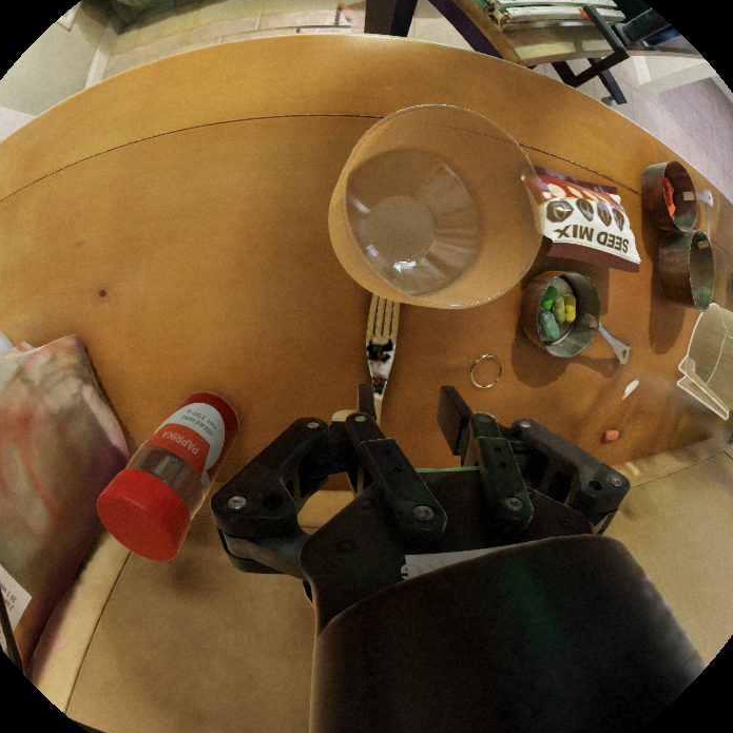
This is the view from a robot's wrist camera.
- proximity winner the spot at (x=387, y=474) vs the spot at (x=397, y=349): the spot at (x=387, y=474)
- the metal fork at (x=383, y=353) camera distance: 226 millimeters
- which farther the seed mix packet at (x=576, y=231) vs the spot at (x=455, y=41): the spot at (x=455, y=41)
